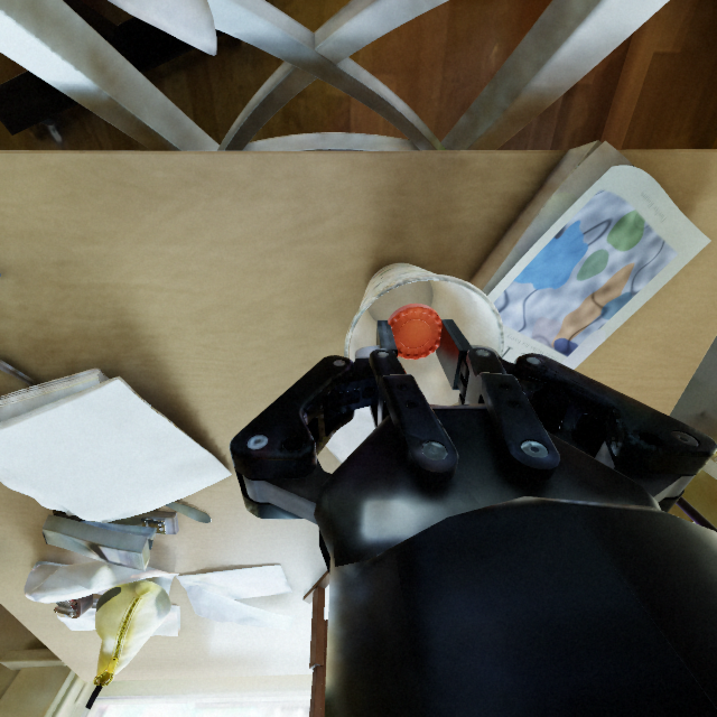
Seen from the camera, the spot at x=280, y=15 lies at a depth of 8.0 inches.
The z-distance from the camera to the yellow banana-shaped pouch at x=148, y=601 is 16.6 inches.
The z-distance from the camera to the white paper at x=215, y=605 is 18.9 inches.
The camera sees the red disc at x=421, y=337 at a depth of 6.6 inches.
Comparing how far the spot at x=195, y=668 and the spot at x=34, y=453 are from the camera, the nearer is the spot at x=34, y=453.
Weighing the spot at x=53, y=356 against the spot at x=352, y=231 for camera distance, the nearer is the spot at x=352, y=231.
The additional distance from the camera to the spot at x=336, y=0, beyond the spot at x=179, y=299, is 17.2 inches.
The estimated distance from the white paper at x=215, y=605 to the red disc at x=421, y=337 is 22.2 inches.
